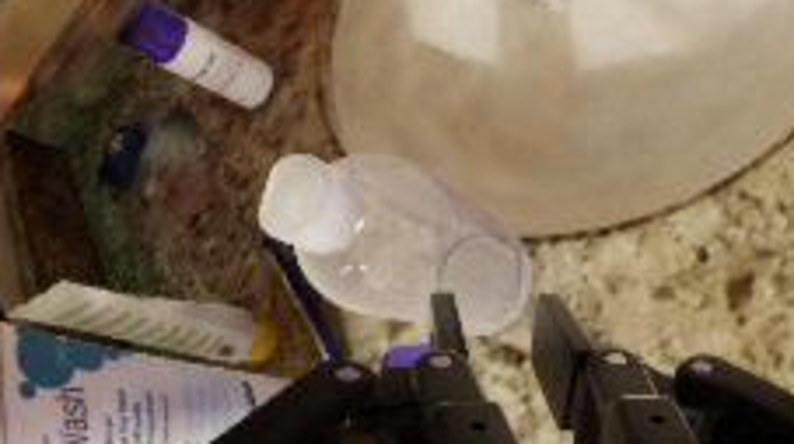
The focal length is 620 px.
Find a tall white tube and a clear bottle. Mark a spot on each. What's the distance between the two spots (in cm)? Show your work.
Tall white tube: pixel (47, 396), depth: about 22.2 cm
Clear bottle: pixel (400, 253), depth: about 20.1 cm
Offset in the image plane: about 15.3 cm
Depth offset = 22.2 - 20.1 = 2.1 cm
Straight-line distance = sqrt(offset in the image plane^2 + depth offset^2) = sqrt(15.3^2 + 2.1^2) = 15.4 cm
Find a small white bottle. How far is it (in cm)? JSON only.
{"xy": [211, 57], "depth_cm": 39.3}
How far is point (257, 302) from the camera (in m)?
0.397
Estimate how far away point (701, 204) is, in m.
0.268
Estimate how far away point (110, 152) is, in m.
0.510
